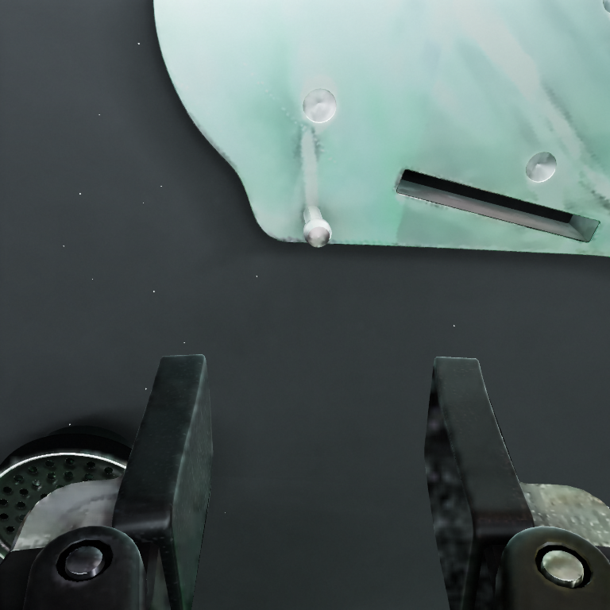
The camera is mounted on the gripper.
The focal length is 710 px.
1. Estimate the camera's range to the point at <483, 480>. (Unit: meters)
0.088 m
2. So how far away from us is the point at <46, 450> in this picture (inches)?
13.1 in
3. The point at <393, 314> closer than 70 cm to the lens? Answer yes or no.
yes
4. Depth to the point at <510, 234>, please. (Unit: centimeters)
31.6 cm
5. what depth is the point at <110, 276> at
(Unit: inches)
13.0 in
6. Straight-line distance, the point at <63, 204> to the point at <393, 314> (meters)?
0.164 m
